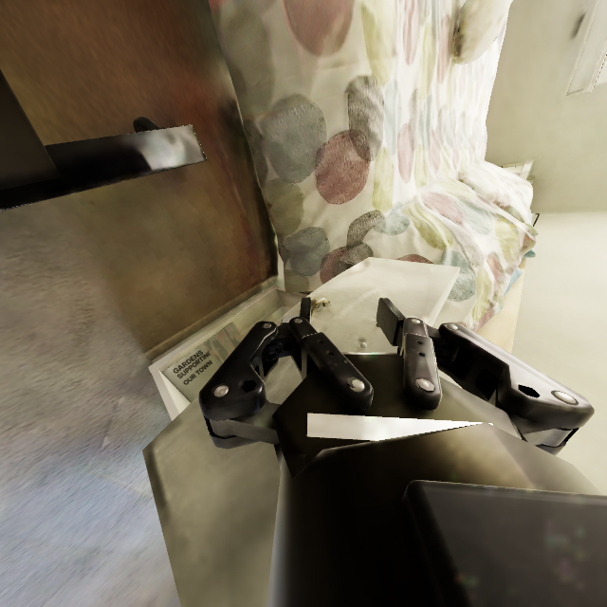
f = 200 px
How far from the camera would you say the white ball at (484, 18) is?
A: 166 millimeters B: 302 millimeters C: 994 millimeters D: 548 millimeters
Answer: D: 548 millimeters
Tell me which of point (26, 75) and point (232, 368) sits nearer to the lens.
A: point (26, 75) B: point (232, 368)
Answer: B: point (232, 368)
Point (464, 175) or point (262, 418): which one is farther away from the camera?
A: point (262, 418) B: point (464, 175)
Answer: B: point (464, 175)
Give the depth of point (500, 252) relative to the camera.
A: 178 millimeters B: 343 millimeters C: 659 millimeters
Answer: C: 659 millimeters
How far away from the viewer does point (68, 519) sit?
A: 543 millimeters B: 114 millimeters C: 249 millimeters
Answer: A: 543 millimeters
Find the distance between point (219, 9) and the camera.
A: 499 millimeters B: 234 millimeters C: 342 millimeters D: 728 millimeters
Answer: C: 342 millimeters
